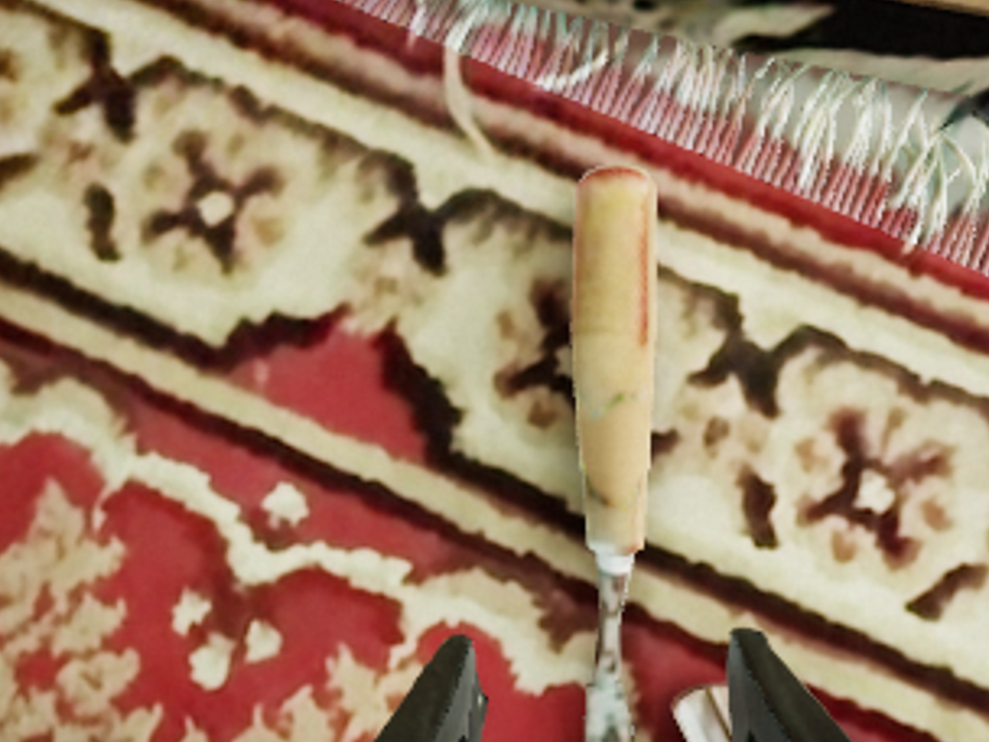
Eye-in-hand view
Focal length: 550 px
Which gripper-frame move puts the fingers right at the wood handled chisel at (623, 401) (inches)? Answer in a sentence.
The fingertips need to go 0.4 in right, 0.2 in up and 3.1 in forward.
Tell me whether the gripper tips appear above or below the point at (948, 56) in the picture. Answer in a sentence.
The gripper tips appear below the point at (948, 56) in the picture.
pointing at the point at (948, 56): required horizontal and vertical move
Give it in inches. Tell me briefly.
That's 4.5 in right and 3.7 in up.
